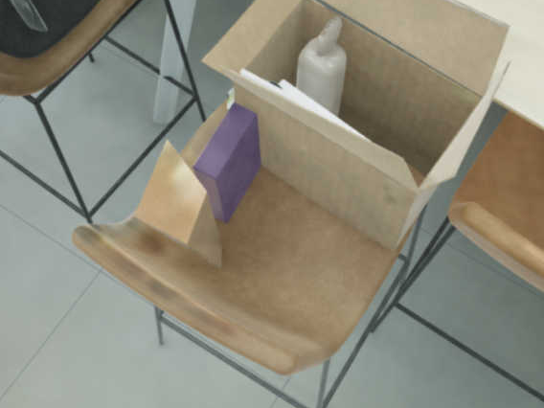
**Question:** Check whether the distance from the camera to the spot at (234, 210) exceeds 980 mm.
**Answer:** Yes.

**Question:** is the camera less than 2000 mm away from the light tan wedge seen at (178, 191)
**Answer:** Yes.

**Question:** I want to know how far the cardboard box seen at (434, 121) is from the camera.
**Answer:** 1315 mm.

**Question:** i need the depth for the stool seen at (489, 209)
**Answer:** 1381 mm.

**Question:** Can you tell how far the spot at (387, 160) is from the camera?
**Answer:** 1051 mm.

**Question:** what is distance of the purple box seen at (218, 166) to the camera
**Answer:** 1182 mm.

